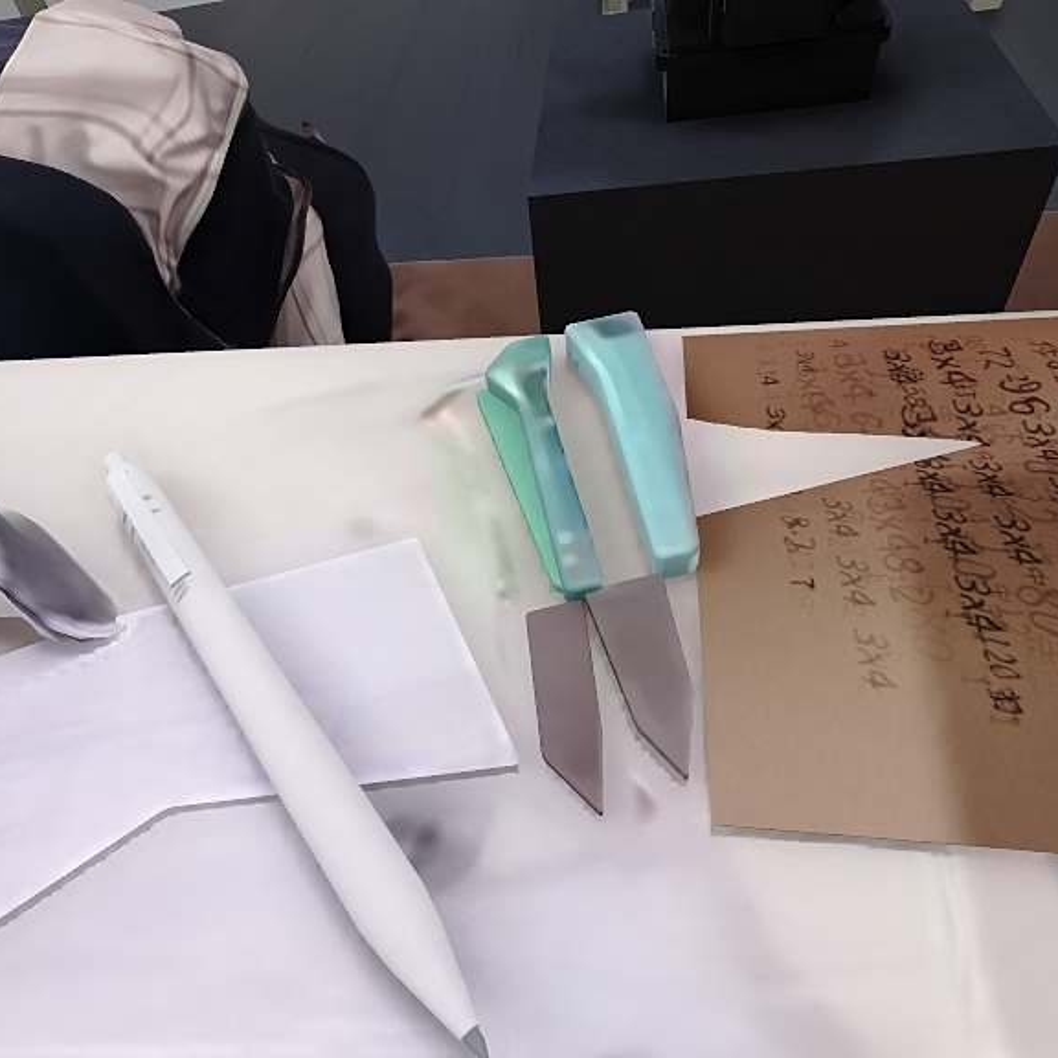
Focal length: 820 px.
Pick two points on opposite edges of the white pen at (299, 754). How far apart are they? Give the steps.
True span ≈ 1.0 cm
Endpoints: (266, 774), (327, 738)
Apparent span = √((327 − 266)² + (774 − 738)²) = 71 px
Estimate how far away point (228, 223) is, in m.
0.43
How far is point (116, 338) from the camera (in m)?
0.35
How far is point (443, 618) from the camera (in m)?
0.14
